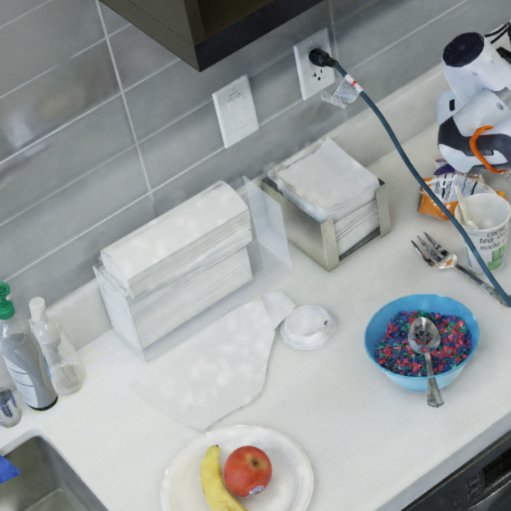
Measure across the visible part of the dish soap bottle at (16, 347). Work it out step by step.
Physical size ≈ 6.0 cm
Opposite edges: (2, 354), (37, 339)
Apparent size = √((37 - 2)² + (354 - 339)²) = 38 px
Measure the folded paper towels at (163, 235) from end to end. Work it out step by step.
Physical size ≈ 23.5 cm
Opposite edges: (115, 264), (237, 193)
Apparent size = √((237 - 115)² + (264 - 193)²) = 141 px
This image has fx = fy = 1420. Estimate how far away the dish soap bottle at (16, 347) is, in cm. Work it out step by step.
Depth = focal length × physical size / apparent size = 1420 × 6.0 / 38 = 224.2 cm
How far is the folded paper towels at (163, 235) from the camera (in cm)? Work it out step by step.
Depth = focal length × physical size / apparent size = 1420 × 23.5 / 141 = 236.7 cm
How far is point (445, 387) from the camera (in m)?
2.18
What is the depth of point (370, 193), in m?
2.36
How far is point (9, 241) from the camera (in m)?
2.19
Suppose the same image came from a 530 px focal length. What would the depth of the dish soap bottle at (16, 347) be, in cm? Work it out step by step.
Depth = focal length × physical size / apparent size = 530 × 6.0 / 38 = 83.7 cm
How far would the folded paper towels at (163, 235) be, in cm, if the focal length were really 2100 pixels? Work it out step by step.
Depth = focal length × physical size / apparent size = 2100 × 23.5 / 141 = 350.0 cm
